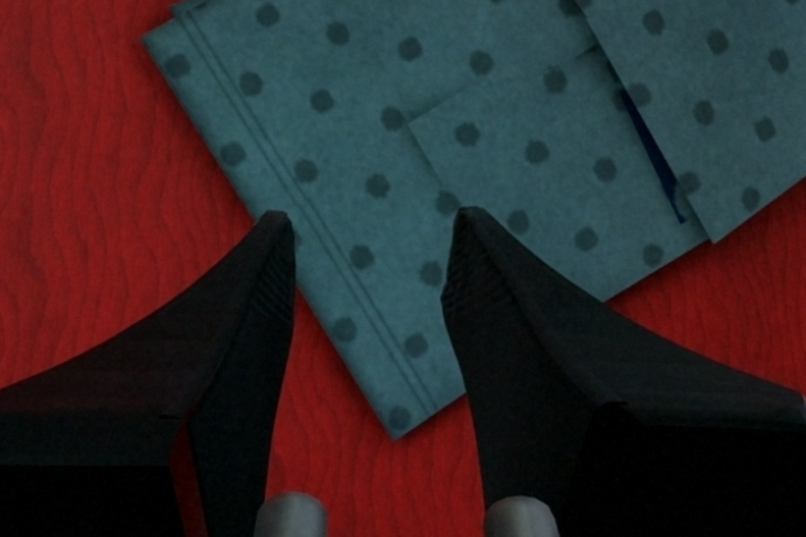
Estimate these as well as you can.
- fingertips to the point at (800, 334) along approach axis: 0.09 m
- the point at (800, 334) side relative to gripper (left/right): right
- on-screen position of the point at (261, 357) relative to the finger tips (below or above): below
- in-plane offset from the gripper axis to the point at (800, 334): right 0.17 m / down 0.10 m
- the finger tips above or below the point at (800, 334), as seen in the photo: above
